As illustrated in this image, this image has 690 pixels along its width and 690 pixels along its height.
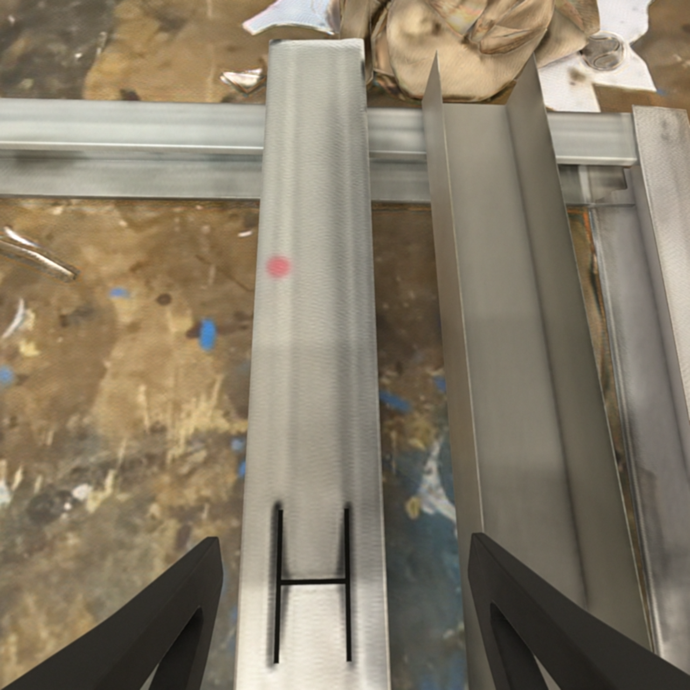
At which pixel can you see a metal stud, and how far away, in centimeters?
(309, 437), 15.0 centimeters

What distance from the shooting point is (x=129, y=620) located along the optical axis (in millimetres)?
65

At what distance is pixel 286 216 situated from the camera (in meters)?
0.179

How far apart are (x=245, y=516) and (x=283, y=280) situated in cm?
9.3

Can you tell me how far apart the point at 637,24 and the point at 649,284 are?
251mm

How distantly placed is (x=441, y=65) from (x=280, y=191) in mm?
194

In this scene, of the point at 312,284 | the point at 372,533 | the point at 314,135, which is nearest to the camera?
the point at 372,533

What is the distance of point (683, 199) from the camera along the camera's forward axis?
0.751 feet

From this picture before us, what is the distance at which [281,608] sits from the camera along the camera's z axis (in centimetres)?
13.4

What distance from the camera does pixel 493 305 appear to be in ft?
0.678

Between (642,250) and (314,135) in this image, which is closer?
(314,135)

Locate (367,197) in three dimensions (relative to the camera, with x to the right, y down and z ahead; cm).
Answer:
(1.1, -6.8, 18.3)

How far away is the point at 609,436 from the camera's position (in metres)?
0.155

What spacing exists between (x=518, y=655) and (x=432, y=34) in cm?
33.2

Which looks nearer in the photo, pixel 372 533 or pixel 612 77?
pixel 372 533

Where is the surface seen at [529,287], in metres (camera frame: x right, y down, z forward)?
(0.097, -0.030, 0.210)

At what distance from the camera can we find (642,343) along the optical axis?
0.257 m

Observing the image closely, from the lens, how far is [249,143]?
0.776 feet
